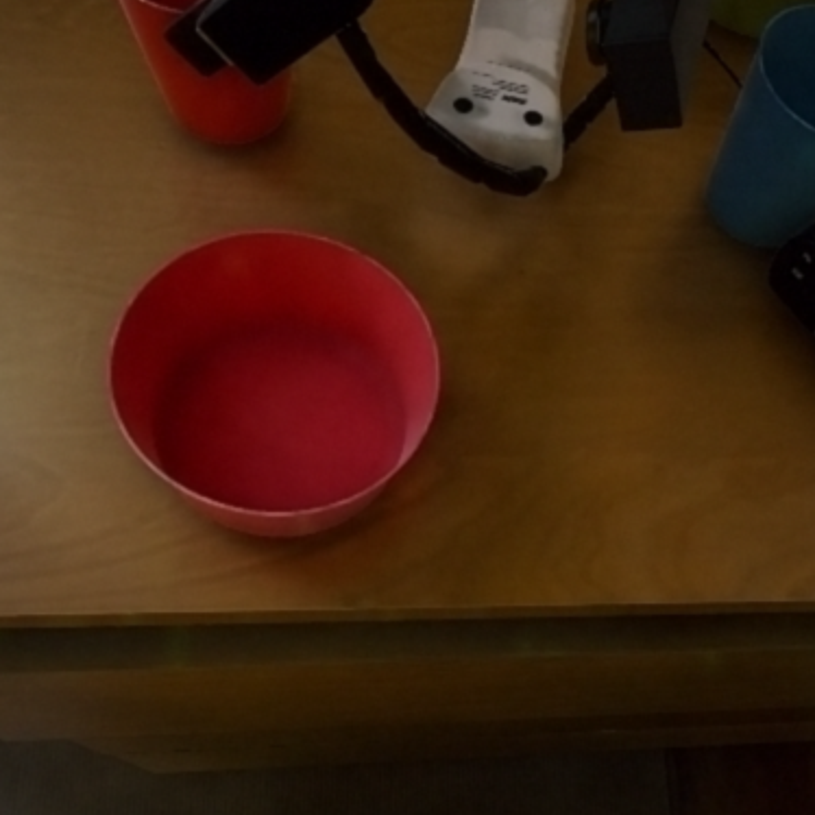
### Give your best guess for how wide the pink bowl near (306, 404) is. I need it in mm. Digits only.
119

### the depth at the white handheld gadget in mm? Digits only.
391

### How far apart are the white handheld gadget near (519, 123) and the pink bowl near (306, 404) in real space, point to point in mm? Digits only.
157

